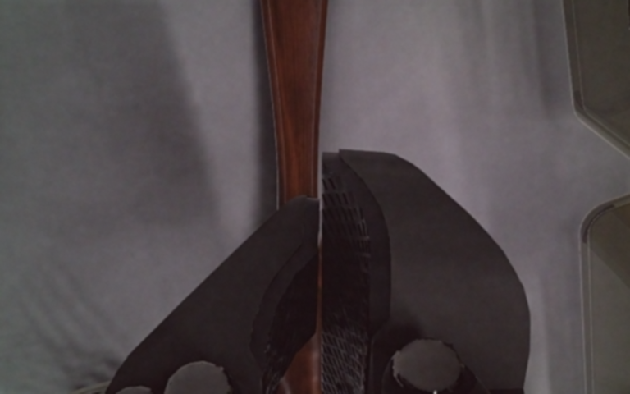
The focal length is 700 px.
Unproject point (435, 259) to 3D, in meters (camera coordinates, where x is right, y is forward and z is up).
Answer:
(0.015, 0.085, -0.008)

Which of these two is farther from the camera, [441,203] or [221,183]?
[221,183]

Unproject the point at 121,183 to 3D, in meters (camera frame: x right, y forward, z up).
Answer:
(-0.048, 0.173, 0.003)

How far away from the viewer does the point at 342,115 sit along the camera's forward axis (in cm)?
17.9

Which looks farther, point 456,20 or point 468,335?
point 456,20

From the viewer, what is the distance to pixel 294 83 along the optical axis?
0.161 m

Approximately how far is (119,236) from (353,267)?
10.0cm

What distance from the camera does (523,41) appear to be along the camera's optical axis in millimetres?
180

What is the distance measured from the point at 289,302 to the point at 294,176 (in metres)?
0.066

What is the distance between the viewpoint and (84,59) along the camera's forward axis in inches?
6.13

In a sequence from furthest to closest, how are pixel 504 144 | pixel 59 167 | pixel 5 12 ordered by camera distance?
1. pixel 504 144
2. pixel 59 167
3. pixel 5 12

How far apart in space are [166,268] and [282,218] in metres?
0.085

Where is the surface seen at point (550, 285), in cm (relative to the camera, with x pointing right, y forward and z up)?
(7.7, 23.0, -2.9)

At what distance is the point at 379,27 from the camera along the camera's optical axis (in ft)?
0.554

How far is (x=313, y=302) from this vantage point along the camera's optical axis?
0.116 meters

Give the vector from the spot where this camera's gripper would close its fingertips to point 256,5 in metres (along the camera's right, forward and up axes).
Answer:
(-0.015, 0.027, 0.045)

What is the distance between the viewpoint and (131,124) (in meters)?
0.166

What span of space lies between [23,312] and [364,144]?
101 millimetres

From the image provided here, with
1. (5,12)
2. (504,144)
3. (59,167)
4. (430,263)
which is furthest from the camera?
(504,144)

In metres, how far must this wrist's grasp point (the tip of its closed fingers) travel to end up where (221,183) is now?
0.055

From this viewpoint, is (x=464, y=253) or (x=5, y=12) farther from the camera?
(x=5, y=12)

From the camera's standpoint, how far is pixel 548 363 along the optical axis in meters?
0.250

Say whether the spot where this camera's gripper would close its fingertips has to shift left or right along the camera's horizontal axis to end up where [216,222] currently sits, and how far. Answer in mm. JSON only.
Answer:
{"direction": "left", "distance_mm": 28}

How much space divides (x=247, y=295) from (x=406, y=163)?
0.030 metres

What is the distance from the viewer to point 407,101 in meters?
0.181

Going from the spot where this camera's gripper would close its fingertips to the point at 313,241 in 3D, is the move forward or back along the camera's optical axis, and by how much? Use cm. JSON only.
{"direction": "back", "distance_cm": 2.2}
